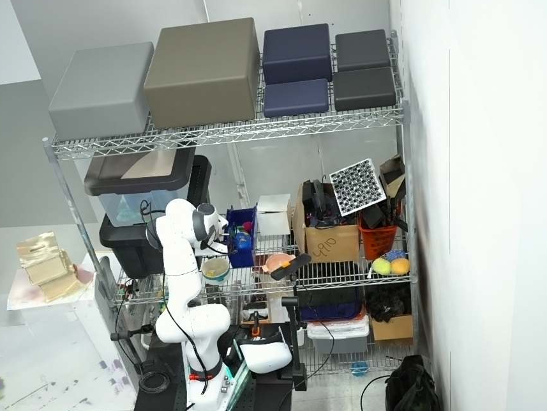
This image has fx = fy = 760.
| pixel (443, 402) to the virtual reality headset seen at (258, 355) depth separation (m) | 0.6 |
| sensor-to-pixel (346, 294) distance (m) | 3.7 |
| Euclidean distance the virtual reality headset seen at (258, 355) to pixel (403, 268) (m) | 0.8 |
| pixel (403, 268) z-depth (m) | 3.2 |
